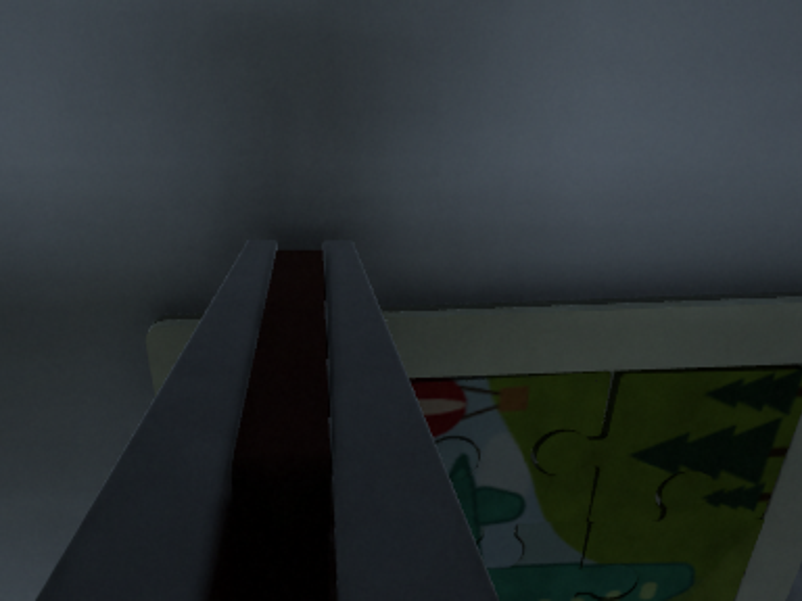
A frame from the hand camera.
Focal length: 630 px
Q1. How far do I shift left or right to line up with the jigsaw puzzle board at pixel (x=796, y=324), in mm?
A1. My estimate is 69 millimeters right.

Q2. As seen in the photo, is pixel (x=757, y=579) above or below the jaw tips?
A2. Pixel (x=757, y=579) appears below the jaw tips in the photo.

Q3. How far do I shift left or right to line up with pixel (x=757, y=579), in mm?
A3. My estimate is 78 millimeters right.

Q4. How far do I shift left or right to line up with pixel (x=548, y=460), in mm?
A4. My estimate is 38 millimeters right.

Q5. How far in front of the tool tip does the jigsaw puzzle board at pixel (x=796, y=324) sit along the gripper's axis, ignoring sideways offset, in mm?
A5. 11 millimeters ahead.

